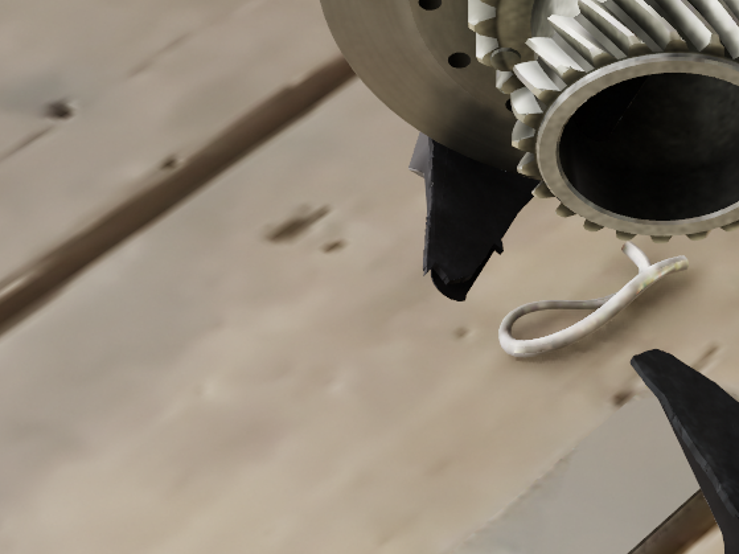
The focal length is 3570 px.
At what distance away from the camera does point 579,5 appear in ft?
1.765

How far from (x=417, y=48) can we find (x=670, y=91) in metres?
0.042

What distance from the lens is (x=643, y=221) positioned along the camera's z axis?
555 mm

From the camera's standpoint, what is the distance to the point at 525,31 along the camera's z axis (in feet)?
1.845

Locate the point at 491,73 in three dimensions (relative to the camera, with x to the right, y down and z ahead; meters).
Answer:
(0.020, -0.033, 0.583)

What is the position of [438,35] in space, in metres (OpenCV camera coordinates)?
(0.011, -0.039, 0.577)

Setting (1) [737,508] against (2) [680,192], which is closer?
(1) [737,508]

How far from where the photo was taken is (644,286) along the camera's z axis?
99.9 cm

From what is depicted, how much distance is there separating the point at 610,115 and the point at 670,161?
1.3cm

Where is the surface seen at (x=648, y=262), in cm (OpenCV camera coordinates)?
(7.9, -0.4, 100.9)

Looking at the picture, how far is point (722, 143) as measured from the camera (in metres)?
0.563

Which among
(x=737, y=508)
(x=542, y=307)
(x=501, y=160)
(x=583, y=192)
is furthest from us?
(x=542, y=307)

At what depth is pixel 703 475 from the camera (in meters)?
0.522

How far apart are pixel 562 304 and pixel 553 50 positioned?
1.517 ft

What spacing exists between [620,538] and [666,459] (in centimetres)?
3.5

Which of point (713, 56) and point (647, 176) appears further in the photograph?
point (647, 176)

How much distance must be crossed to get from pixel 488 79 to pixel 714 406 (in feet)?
0.266

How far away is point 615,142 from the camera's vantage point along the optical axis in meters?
0.566

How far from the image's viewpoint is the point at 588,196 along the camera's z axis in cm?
55.3

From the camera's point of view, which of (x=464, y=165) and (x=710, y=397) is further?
(x=464, y=165)

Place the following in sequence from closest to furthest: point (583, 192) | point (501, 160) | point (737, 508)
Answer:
point (737, 508), point (583, 192), point (501, 160)

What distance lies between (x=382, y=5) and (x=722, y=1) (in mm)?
67

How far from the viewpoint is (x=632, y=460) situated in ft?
3.111
